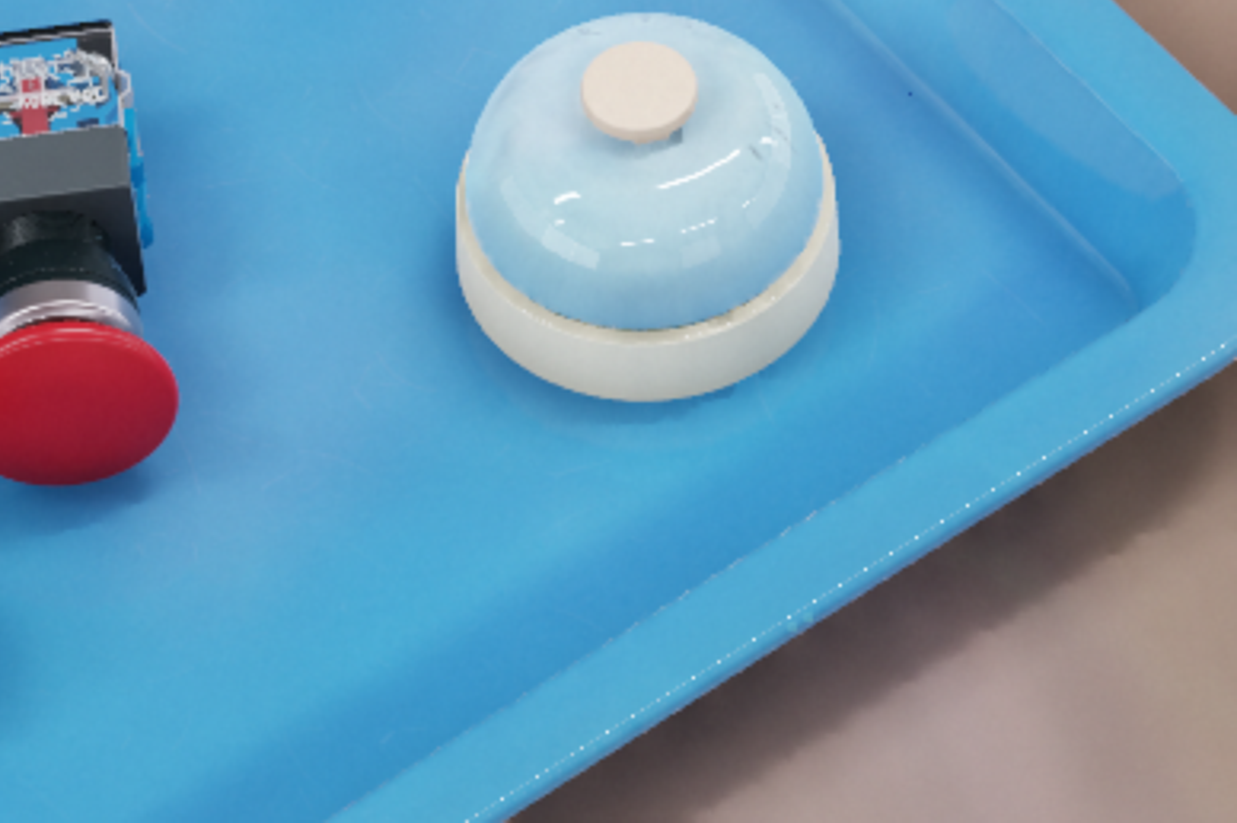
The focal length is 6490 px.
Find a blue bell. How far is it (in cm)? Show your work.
Pixel: (632, 170)
Opposite edges: (647, 12), (647, 401)
Span in pixels = 401 - 12 = 389 px
Actual span ≈ 6.7 cm
Depth = focal length · actual span / span in pixels = 6490 · 6.7 / 389 = 111.8 cm
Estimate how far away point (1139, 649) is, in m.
1.078
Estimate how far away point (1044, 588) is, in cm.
108.7
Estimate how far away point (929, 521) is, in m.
1.059
